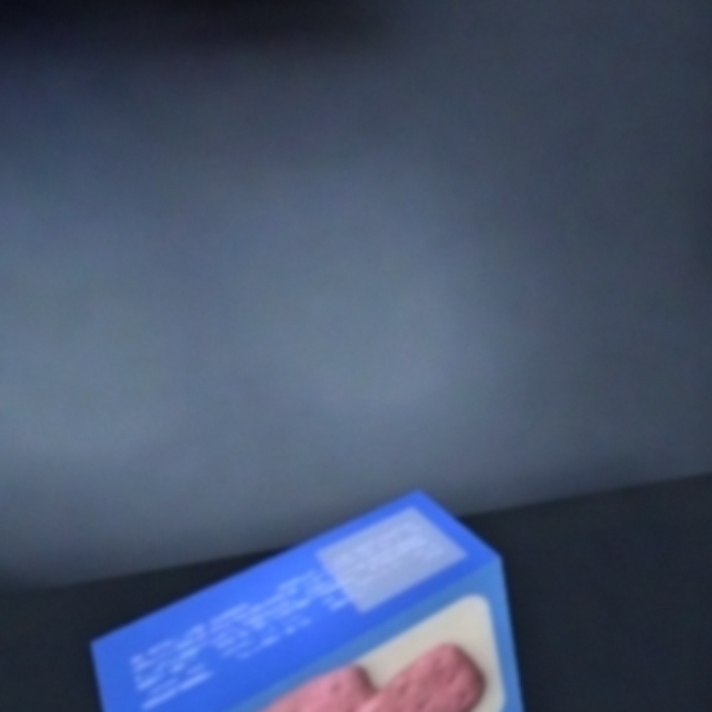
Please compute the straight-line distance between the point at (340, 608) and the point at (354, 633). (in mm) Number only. 9
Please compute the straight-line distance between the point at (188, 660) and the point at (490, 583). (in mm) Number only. 67
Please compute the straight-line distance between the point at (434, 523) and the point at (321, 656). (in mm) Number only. 47
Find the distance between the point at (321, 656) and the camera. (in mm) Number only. 111
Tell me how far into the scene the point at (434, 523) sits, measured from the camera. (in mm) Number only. 144
